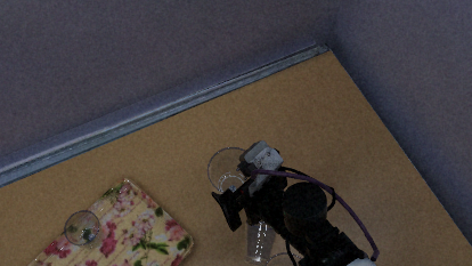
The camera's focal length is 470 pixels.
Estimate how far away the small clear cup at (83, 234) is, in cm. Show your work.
Real size ~ 7.3 cm
Edges: (76, 212), (89, 249)
Apparent size = sqrt((89 - 76)**2 + (249 - 212)**2) = 39 px
Distance = focal length * real size / apparent size = 470 * 7.3 / 39 = 88.0 cm
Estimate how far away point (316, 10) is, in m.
1.062
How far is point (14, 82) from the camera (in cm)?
82.8
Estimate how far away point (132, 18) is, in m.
0.822
